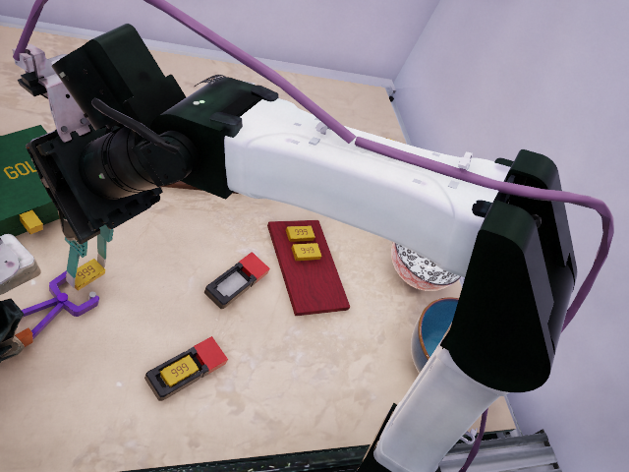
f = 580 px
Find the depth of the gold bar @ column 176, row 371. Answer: 67.7 cm
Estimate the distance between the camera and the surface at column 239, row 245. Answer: 83.3 cm
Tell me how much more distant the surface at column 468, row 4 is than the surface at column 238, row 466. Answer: 37.1 cm
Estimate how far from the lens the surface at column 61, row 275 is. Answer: 70.0 cm
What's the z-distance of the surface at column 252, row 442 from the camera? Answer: 67.1 cm
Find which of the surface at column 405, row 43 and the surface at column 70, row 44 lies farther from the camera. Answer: the surface at column 405, row 43
